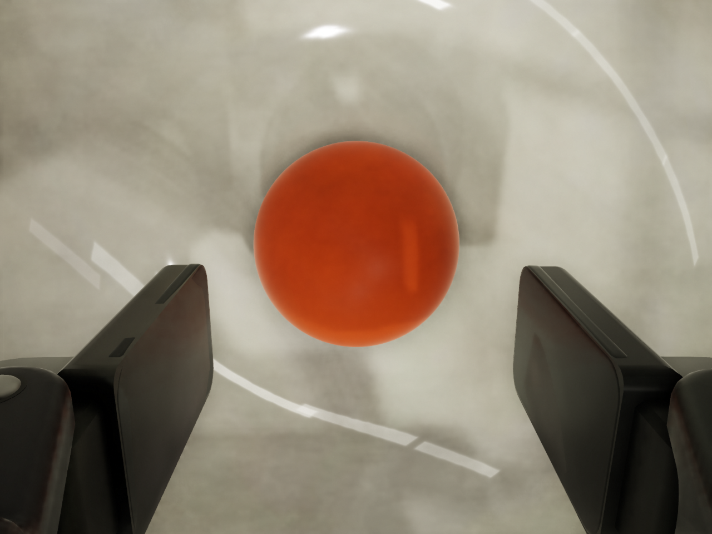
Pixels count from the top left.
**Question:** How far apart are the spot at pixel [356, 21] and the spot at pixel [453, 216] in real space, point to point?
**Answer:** Around 43 millimeters, point to point.

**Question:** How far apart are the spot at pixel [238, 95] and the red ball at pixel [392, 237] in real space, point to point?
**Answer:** Around 48 millimeters, point to point.

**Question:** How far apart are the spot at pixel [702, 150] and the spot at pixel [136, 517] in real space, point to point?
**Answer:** Around 108 millimeters, point to point.

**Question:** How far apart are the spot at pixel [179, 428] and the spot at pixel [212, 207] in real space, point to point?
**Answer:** Around 59 millimeters, point to point.

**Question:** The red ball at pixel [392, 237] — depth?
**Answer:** Its depth is about 95 millimeters.

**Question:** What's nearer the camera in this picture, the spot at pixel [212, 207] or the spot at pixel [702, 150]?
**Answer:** The spot at pixel [702, 150], I think.

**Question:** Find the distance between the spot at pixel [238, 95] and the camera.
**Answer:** 119 millimeters or so.

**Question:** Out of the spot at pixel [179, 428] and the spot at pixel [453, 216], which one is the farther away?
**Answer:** The spot at pixel [453, 216] is the farther one.

